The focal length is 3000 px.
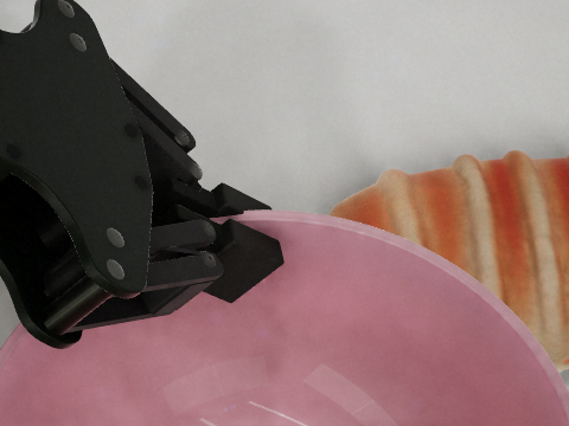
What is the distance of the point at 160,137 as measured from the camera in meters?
0.722

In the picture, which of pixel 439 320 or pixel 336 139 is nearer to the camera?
pixel 439 320

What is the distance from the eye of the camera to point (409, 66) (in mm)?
890

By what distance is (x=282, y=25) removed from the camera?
2.938ft

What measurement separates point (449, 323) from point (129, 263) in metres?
0.098

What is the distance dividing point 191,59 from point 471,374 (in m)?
0.188

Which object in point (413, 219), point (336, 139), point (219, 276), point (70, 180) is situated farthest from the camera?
point (336, 139)

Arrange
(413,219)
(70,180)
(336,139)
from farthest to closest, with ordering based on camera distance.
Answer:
(336,139) > (413,219) > (70,180)

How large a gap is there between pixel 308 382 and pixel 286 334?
0.049ft

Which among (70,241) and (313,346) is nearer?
(70,241)

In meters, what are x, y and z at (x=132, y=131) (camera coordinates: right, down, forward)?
(-0.036, -0.019, 0.707)

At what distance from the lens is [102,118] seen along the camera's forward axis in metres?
0.701

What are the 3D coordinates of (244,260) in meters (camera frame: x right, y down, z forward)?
(-0.010, 0.012, 0.726)

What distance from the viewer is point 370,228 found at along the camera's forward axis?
2.389ft

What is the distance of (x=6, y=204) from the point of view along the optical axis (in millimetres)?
692

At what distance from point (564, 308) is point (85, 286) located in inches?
7.40

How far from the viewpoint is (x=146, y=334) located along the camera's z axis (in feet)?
2.452

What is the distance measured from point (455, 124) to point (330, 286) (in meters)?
0.148

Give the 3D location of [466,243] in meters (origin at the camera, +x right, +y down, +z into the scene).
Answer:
(0.050, 0.008, 0.816)

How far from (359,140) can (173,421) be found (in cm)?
14.6

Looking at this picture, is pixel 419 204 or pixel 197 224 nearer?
pixel 197 224

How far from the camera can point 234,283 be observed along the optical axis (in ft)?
2.403

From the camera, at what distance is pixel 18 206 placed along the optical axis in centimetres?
69.5
